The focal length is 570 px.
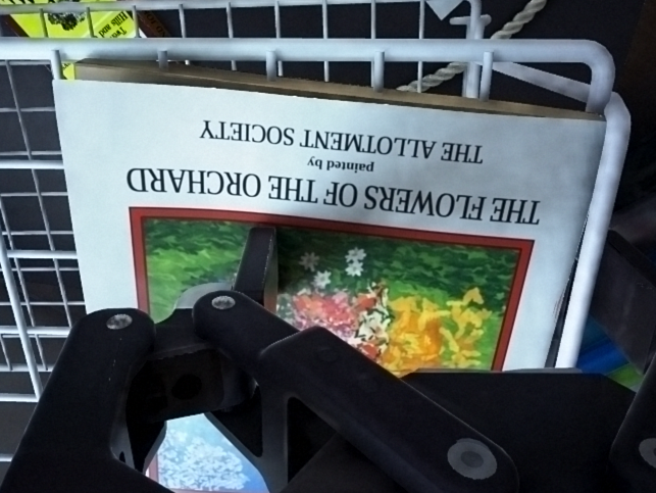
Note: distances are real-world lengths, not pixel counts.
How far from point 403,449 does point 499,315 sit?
95mm

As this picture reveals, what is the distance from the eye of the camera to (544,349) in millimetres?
164

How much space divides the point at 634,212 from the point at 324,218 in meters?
0.885

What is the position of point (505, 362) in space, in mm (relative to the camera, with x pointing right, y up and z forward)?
(52, -34, 166)

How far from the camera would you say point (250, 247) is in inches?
5.45

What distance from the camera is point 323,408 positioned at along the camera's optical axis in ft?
0.272

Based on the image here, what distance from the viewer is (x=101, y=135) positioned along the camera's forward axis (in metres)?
0.136

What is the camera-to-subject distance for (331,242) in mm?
152

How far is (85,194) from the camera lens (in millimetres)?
142

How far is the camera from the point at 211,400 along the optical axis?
0.112m

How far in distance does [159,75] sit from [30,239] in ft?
1.741

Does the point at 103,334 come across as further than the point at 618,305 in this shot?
No

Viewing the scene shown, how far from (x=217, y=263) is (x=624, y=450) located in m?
0.110

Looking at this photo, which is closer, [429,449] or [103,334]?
[429,449]

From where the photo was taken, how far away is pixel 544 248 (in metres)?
0.150

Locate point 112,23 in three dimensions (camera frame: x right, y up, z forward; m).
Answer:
(-0.184, 0.190, 0.490)
